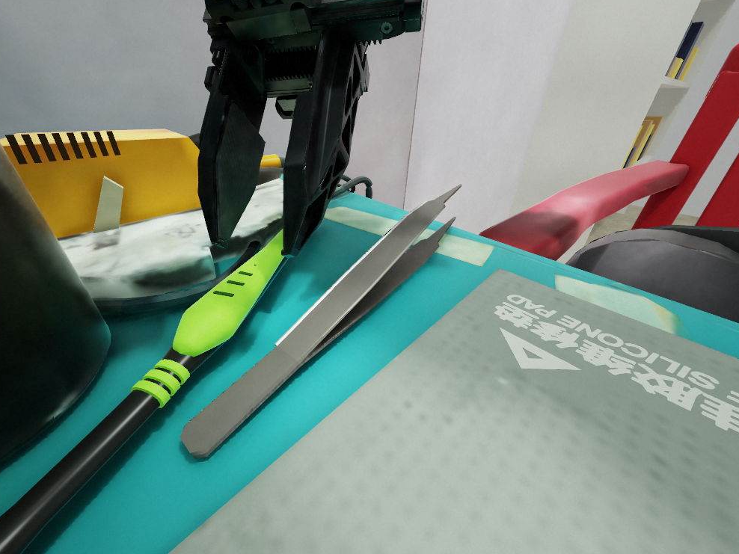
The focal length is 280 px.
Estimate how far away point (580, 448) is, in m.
0.060
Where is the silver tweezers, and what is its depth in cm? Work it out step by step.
Location: (320, 327)
Opposite edges: (190, 453), (430, 224)
Size in pixels = √((430 − 190)² + (453 − 224)²) = 332 px
True size ≈ 10.7 cm
Distance from the camera = focal length × true size / size in pixels = 280 × 10.7 / 332 = 9.0 cm
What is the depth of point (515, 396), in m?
0.071
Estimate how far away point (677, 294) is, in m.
0.142
